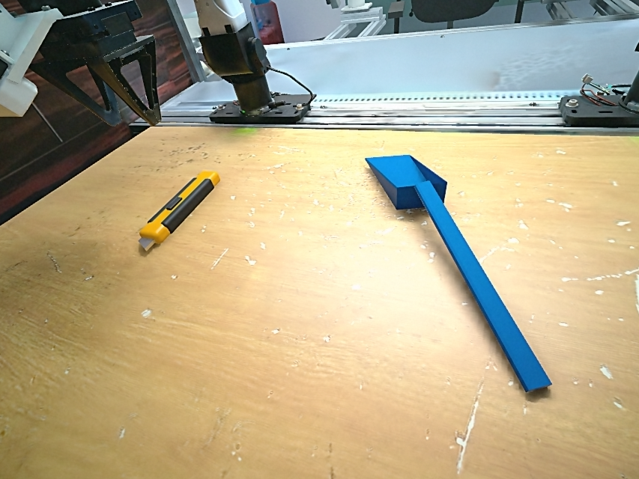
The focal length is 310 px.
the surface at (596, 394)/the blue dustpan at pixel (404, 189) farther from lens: The blue dustpan at pixel (404, 189)
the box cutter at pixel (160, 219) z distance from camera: 0.398 m
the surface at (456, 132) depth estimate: 0.460 m
